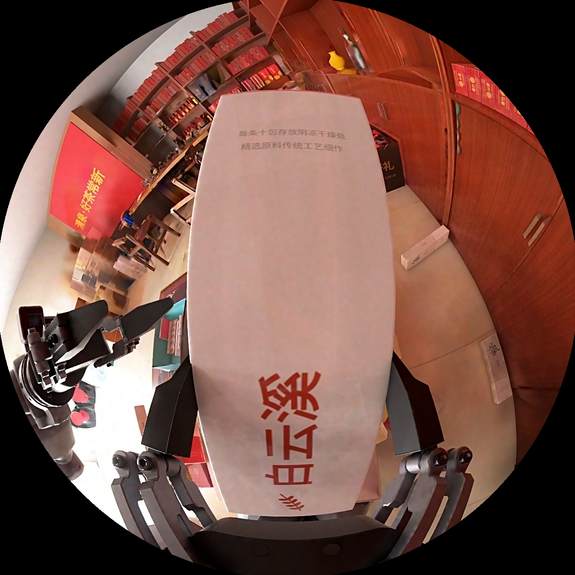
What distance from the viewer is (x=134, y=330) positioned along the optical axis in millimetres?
126

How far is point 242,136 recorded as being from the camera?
79 mm

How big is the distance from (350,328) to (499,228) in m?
0.713

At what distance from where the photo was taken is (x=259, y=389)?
0.076 metres

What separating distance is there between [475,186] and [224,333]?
0.785 meters

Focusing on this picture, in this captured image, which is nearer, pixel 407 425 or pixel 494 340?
pixel 407 425

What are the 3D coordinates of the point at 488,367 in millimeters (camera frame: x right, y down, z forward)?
(790, 314, 453)

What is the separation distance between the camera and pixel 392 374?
74 millimetres

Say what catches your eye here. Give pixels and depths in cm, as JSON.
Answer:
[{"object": "white carton", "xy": [289, 256], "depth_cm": 7.7}]

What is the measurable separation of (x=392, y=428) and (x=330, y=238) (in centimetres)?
8.8

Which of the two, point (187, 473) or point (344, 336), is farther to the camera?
point (187, 473)

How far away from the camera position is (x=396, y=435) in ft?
0.198

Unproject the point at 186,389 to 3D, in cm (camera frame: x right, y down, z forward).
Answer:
(-4.1, 4.2, 6.8)

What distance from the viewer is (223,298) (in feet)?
0.251

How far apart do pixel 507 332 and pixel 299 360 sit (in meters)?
0.890

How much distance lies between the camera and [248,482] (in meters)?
0.073

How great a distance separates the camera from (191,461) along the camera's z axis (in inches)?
13.58

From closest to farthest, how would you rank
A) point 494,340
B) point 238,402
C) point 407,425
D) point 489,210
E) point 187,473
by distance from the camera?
point 407,425
point 238,402
point 489,210
point 187,473
point 494,340
